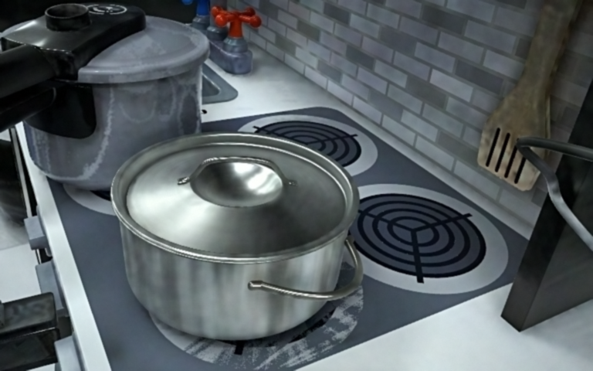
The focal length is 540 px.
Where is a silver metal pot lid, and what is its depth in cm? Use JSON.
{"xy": [289, 210], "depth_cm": 25.1}
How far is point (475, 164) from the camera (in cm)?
39.3
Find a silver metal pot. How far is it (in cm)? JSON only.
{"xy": [168, 275], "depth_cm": 22.9}
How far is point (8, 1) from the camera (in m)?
0.611
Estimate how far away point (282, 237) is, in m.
0.237
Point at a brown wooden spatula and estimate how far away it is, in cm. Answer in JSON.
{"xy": [555, 32], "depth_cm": 30.6}
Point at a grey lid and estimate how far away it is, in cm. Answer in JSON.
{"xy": [92, 41], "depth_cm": 29.9}
